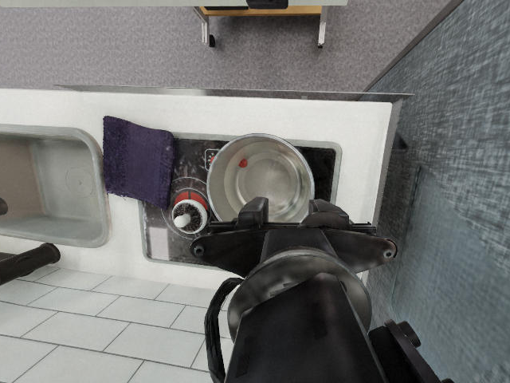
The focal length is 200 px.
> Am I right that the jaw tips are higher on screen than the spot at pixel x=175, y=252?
Yes.
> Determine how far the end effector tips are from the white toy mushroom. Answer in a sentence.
It measures 15 cm.
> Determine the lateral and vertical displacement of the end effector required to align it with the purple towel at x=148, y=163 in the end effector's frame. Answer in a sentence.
Move the gripper 18 cm to the left and 4 cm up.
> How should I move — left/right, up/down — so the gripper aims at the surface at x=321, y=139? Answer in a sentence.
Move the gripper 4 cm to the right and 7 cm up.
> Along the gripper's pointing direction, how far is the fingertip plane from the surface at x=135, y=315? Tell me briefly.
Approx. 6 cm.
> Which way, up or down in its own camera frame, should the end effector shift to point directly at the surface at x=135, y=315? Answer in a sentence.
The answer is down.
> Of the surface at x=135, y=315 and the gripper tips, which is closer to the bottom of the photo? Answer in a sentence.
The surface at x=135, y=315 is closer to the bottom edge than the gripper tips.
